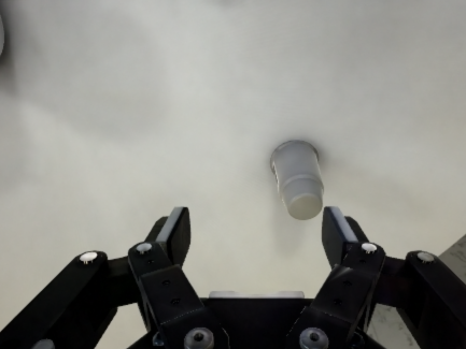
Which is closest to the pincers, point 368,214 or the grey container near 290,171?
That would be the grey container near 290,171.
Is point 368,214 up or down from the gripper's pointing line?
Go down.
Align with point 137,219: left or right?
Left, no doubt.
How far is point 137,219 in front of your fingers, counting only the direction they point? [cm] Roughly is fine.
Approx. 16 centimetres.
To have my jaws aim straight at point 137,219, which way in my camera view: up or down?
Nudge it down.
